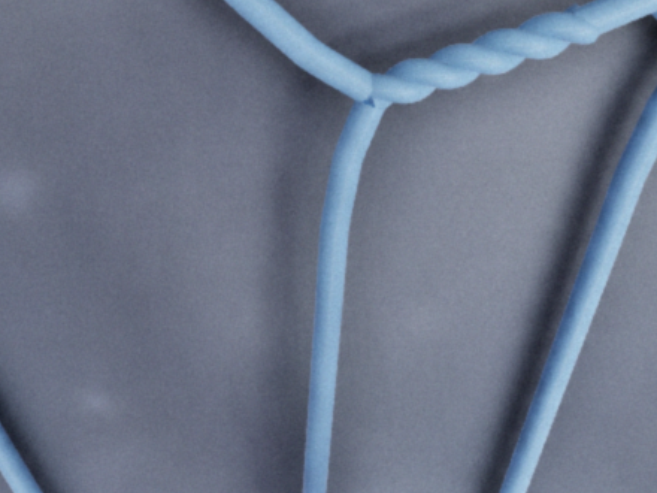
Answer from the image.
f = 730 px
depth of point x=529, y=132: 10.0 centimeters
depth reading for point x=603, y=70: 9.6 centimeters
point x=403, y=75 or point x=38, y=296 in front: point x=403, y=75
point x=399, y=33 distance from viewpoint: 9.1 centimeters
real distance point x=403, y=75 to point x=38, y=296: 6.7 centimeters
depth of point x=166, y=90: 9.3 centimeters
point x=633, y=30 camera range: 9.3 centimeters
